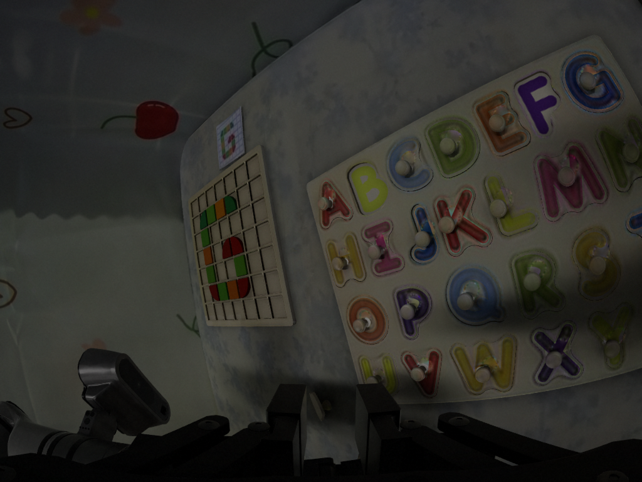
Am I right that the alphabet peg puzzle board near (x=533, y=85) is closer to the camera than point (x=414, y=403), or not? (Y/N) Y.
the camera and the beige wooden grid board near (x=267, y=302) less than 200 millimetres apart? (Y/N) N.
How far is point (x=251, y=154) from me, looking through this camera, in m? 0.375 metres.
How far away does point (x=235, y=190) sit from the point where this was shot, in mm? 402 millimetres.
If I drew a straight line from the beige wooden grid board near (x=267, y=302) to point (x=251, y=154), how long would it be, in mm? 187 millimetres.
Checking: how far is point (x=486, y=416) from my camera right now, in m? 0.200 metres.
